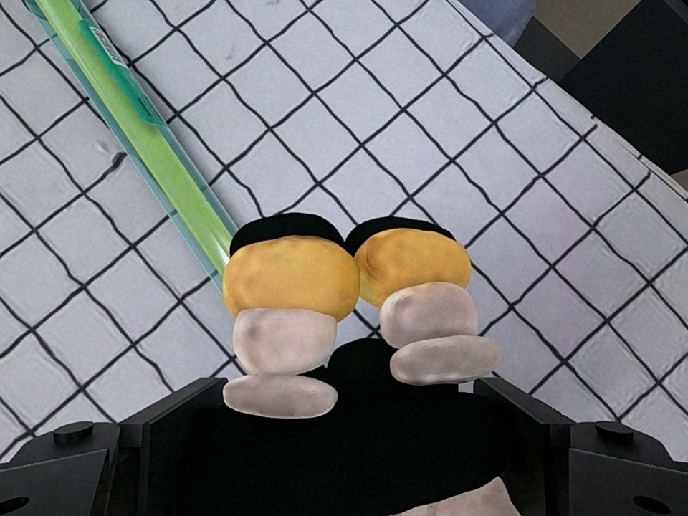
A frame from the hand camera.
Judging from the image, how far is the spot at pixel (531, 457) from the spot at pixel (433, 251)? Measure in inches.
1.9 inches

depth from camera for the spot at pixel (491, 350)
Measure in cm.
7.3 centimeters

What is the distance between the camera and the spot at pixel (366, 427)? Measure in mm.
70 millimeters

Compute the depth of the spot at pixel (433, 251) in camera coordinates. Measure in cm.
8.6 centimeters

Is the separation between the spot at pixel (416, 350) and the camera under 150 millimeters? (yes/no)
Yes

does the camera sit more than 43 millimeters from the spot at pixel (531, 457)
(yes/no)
Yes

